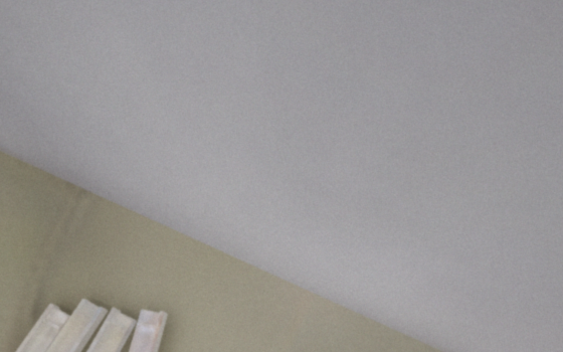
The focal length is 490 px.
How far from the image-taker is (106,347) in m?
0.14

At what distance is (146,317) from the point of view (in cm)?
14.8

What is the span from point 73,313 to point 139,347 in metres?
0.02

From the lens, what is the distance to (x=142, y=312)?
14.8 cm

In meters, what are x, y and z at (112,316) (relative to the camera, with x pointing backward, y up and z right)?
(-0.148, -0.042, -0.051)

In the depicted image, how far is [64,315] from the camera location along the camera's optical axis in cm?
14.8

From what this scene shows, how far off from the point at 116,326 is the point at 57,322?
18 millimetres

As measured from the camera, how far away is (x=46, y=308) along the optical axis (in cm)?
14.9

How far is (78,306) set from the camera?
14.9 cm

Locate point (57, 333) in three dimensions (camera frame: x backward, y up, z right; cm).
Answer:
(-14.6, -4.7, -6.7)

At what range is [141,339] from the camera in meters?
0.14

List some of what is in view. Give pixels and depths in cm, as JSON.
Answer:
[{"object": "white connector", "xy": [76, 333], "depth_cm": 14.6}]

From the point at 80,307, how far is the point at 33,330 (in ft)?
0.05

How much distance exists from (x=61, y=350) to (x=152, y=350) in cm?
2.7

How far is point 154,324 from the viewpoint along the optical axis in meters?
0.15
